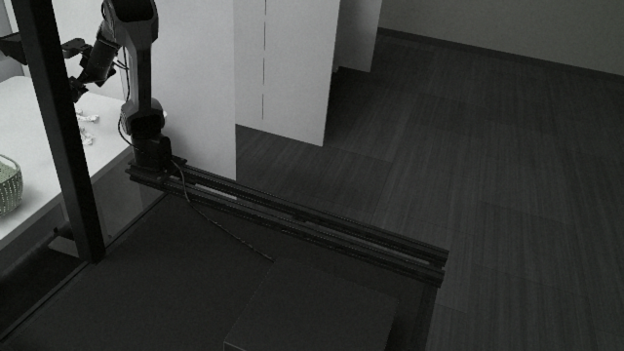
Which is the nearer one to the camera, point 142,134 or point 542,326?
point 142,134

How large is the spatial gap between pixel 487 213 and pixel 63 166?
2100 mm

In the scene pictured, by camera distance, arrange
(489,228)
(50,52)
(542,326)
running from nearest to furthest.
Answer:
1. (50,52)
2. (542,326)
3. (489,228)

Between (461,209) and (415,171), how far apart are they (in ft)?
1.216

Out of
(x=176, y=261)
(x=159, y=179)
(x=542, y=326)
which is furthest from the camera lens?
(x=542, y=326)

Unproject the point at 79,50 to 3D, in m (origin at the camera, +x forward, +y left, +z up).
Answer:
(1.217, 0.619, 0.334)

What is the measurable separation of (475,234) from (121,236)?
5.714ft

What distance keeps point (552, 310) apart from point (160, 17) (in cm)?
188.1

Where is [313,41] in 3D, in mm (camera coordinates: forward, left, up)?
(2435, -8, 715)

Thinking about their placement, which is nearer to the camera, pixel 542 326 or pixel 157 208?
pixel 157 208

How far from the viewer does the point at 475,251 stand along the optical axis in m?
2.171

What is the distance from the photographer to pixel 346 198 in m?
2.404

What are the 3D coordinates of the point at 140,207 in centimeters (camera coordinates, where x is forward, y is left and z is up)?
(184.0, 68.9, -12.8)

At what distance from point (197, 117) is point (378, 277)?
836 millimetres

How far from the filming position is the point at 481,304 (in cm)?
191.5

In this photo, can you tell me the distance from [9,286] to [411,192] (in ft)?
6.229

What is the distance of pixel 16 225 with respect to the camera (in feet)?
3.382

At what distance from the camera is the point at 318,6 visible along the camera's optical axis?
7.624 feet

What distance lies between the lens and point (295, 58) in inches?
99.43

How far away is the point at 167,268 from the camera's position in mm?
989

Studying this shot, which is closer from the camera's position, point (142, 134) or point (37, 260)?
point (142, 134)

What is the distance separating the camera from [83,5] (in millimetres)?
1411

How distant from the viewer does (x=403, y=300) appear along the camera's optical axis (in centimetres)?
98.4
